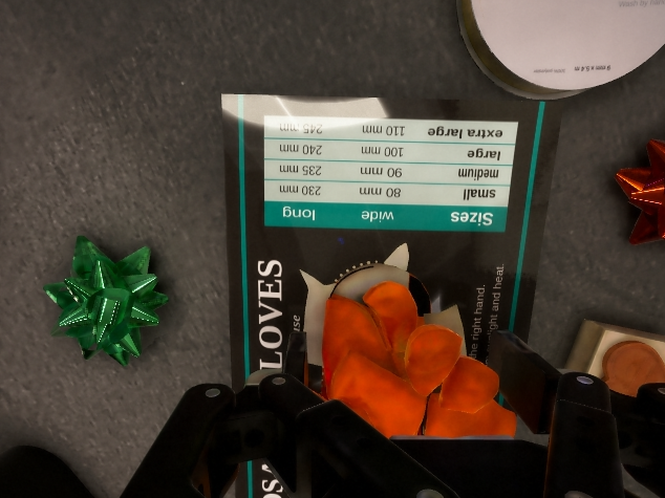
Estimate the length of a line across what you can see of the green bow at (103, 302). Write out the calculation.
Actual span: about 6.2 cm
Edges: (77, 341), (140, 248)
Span in pixels = sqrt((140 - 77)^2 + (341 - 248)^2) = 112 px
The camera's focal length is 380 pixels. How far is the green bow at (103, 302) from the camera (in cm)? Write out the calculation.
Depth = focal length * actual span / span in pixels = 380 * 6.2 / 112 = 21.0 cm
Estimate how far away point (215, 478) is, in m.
0.107
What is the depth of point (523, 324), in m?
0.164
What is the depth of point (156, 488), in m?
0.075
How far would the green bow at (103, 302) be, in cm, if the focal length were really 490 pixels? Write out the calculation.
Depth = focal length * actual span / span in pixels = 490 * 6.2 / 112 = 27.1 cm
